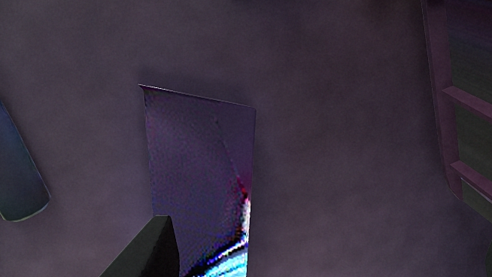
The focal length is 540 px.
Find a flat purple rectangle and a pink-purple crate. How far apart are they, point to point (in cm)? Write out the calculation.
Flat purple rectangle: at (203, 203), depth ~ 25.1 cm
Pink-purple crate: at (433, 11), depth ~ 23.8 cm
Difference in the image plane ~ 13.5 cm
Depth difference = 25.1 - 23.8 = 1.3 cm
Straight-line distance = sqrt(difference in the image plane**2 + depth difference**2) = sqrt(13.5**2 + 1.3**2) = 13.6 cm
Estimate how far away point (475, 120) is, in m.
0.25
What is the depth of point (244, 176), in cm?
25.1
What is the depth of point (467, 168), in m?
0.27
